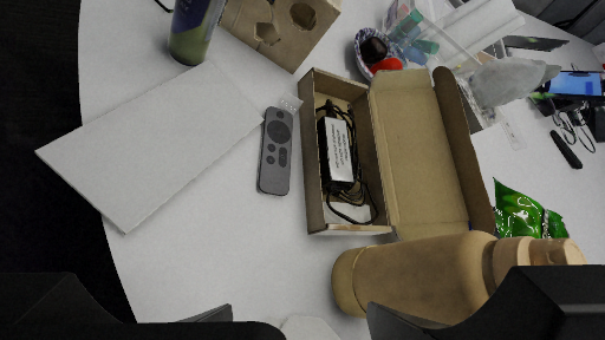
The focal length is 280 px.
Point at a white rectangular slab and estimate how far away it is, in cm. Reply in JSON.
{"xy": [111, 158], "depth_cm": 30.2}
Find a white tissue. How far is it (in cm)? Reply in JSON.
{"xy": [509, 83], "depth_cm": 47.6}
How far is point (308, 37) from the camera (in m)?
0.423
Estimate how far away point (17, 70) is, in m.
0.945
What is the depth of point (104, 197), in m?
0.288
